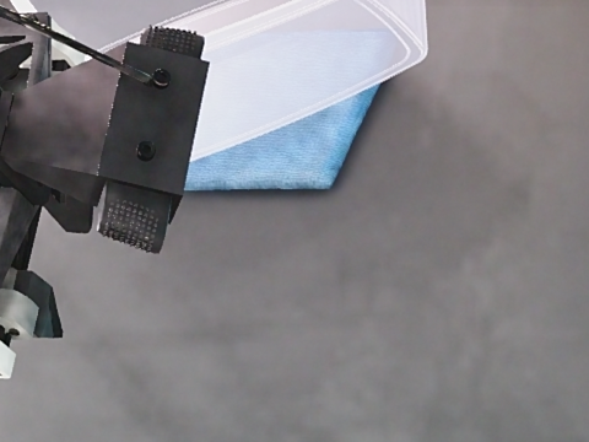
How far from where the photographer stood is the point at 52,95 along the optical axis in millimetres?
702

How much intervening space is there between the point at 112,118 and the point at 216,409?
0.690 feet

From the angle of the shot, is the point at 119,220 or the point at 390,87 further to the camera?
the point at 390,87

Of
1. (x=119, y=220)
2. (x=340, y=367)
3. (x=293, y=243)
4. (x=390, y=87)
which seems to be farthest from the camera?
(x=390, y=87)

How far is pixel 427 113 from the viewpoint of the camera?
3.334 feet

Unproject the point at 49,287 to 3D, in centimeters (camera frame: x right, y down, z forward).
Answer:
(-10.1, 2.8, 77.1)

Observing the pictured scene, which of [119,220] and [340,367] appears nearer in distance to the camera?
[119,220]

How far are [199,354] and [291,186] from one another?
132 mm

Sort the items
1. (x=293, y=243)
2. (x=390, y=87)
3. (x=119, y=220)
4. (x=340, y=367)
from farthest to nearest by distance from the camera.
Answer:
(x=390, y=87)
(x=293, y=243)
(x=340, y=367)
(x=119, y=220)

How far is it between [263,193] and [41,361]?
15.7cm

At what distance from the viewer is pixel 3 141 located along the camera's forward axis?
0.707 metres

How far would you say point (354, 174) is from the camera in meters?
0.982

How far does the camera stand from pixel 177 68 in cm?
69.3

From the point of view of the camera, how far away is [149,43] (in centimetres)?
70.0

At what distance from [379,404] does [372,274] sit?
9.7cm

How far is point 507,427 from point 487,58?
310mm

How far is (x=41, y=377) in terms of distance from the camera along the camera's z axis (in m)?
0.895

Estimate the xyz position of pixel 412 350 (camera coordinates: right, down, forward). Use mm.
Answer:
(54, 59, 853)

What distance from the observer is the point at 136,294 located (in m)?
0.935

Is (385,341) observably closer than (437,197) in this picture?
Yes

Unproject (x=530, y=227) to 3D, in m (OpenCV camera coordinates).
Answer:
(0.115, 0.003, 0.912)

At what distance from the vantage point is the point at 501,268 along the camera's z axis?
0.890 meters

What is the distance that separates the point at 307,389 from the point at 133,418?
8.1 cm
